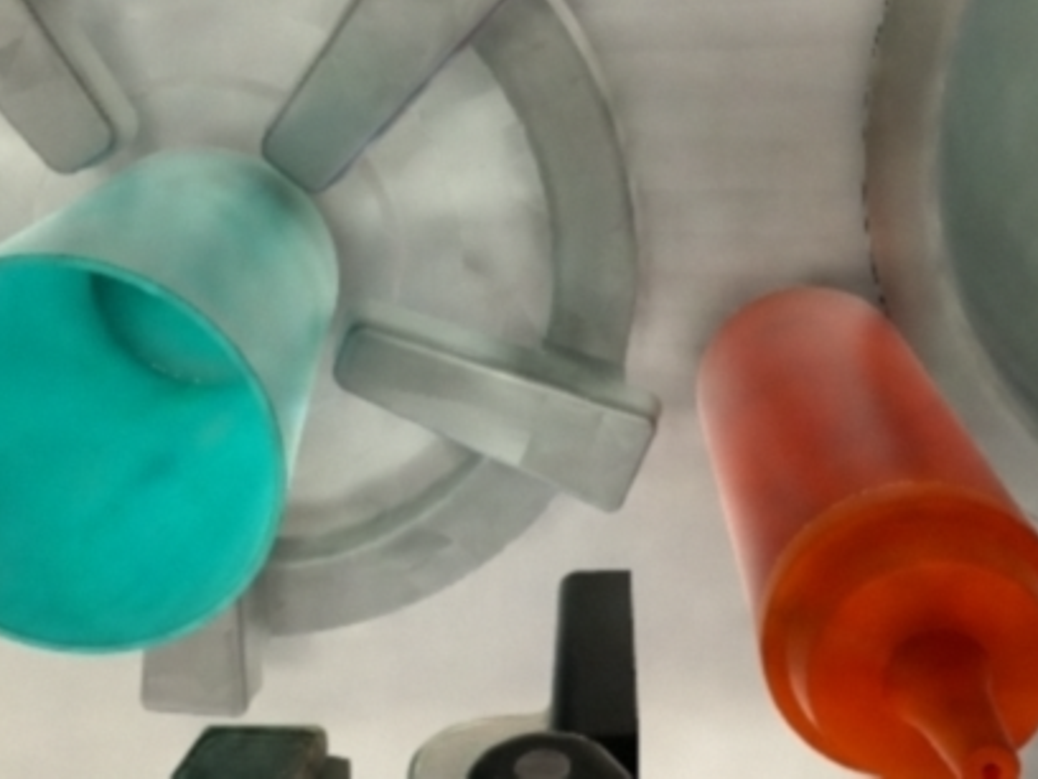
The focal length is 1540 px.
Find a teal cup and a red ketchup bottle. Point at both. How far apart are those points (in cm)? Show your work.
Teal cup: pixel (128, 431), depth: about 21.8 cm
Red ketchup bottle: pixel (833, 507), depth: about 16.8 cm
Gap across the image: about 9.2 cm
Depth gap = 21.8 - 16.8 = 5.0 cm
Distance = sqrt(gap across the image^2 + depth gap^2) = sqrt(9.2^2 + 5.0^2) = 10.5 cm
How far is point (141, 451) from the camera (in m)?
0.215
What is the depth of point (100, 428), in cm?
21.5
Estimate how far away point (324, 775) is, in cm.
11.4
